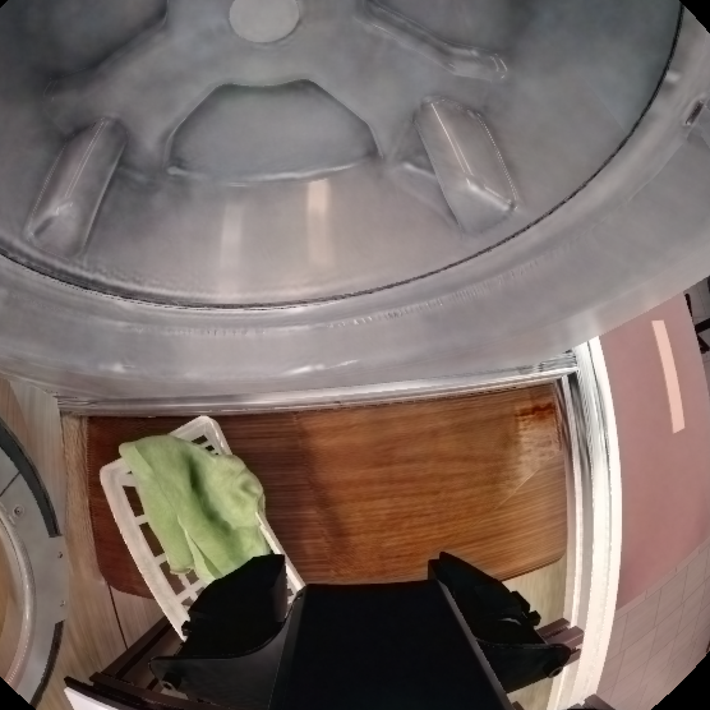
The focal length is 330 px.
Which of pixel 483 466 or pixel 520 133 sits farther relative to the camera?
pixel 483 466

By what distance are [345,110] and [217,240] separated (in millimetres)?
98

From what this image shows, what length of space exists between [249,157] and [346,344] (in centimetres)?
12.3

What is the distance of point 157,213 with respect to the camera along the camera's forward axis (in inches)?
5.65

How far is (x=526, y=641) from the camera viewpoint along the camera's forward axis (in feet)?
0.175

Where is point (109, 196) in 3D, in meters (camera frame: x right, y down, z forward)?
(-0.125, -0.080, 0.121)

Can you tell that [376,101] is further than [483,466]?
No

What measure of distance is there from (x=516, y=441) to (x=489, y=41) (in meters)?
0.280

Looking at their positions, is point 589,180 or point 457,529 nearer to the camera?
point 589,180

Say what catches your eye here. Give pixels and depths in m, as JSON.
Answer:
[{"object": "green cloth", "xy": [217, 492], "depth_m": 0.164}, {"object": "washing machine", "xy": [642, 244], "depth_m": 0.078}]

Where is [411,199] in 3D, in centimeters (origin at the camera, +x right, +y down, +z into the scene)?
(3.0, -8.0, 15.7)

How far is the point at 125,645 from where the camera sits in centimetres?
18.5

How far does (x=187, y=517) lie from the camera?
15.7 cm

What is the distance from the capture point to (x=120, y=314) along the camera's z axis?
13.2 cm

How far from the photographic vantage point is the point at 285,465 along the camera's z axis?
0.238 meters

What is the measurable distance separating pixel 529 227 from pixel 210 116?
0.161 meters

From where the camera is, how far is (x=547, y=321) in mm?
124

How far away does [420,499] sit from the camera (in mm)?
238
